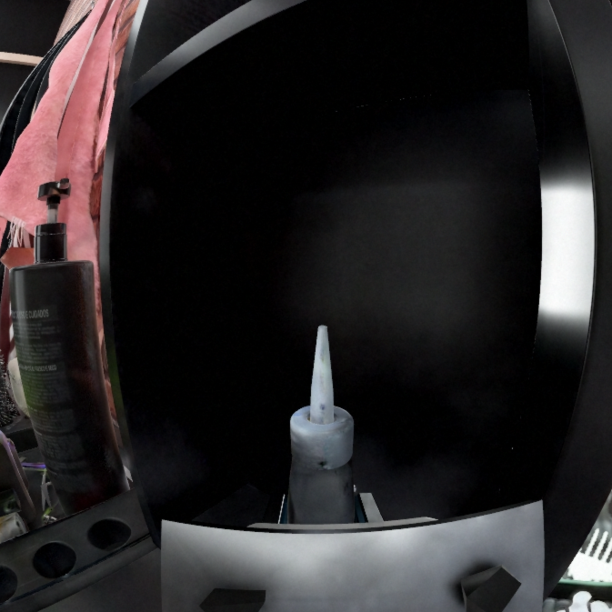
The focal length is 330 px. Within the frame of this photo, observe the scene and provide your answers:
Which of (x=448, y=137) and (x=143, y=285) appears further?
(x=143, y=285)

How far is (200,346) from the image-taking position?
19.1cm

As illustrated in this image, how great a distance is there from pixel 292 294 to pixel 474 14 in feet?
0.528

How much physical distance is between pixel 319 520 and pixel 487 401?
0.307ft

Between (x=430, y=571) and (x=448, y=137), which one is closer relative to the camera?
(x=430, y=571)

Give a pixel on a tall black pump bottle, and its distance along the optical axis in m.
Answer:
[89,454], 0.216 m

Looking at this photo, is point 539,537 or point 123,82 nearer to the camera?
point 539,537

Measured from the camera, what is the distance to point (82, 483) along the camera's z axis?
209 millimetres

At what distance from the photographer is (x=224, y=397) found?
210 mm

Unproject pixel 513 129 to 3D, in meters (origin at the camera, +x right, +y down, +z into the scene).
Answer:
(0.090, -0.078, 0.110)

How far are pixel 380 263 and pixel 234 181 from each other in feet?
0.368

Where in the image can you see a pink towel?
[30,163]

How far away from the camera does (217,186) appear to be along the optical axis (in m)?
0.190

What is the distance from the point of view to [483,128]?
118 mm

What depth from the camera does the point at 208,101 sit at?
0.139 m

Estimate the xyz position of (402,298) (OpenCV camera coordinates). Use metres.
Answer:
(0.045, -0.004, 0.150)

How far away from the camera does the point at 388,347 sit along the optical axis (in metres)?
0.157

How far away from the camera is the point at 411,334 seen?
0.150 m

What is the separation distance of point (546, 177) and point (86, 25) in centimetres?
61.4
